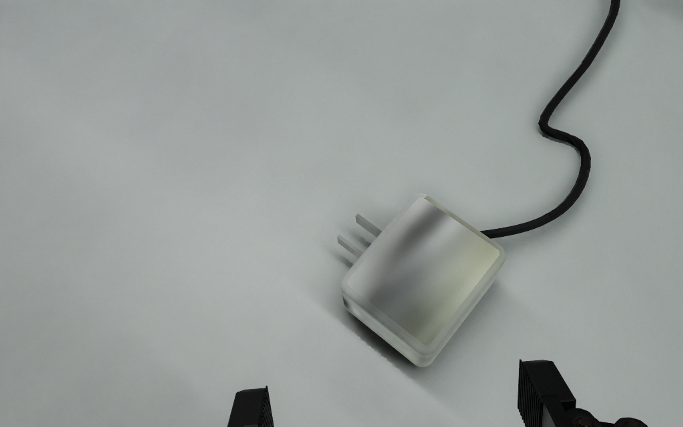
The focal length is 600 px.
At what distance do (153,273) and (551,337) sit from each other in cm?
17.7

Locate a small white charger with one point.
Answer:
(416, 260)

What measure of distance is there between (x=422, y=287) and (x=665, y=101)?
166mm

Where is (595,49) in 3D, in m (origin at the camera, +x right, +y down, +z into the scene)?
(0.126, -0.081, 0.295)

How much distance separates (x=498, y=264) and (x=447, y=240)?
21 millimetres

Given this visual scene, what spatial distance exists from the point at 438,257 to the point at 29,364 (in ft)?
0.596

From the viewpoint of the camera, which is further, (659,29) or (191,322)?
(659,29)

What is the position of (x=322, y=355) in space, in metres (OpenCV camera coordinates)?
(-0.008, 0.060, 0.252)

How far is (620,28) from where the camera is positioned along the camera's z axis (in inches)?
12.29

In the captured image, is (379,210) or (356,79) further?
(356,79)

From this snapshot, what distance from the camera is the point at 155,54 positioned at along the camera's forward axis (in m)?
0.325

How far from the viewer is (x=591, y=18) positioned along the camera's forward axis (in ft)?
1.037

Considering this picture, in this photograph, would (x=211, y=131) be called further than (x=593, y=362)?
Yes

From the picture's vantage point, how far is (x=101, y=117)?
31.0 cm

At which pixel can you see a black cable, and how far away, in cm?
(615, 8), 30.3 cm

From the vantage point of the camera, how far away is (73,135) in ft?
1.004

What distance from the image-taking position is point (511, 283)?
0.259 metres

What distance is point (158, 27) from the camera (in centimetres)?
33.3

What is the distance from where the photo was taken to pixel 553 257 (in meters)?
0.263
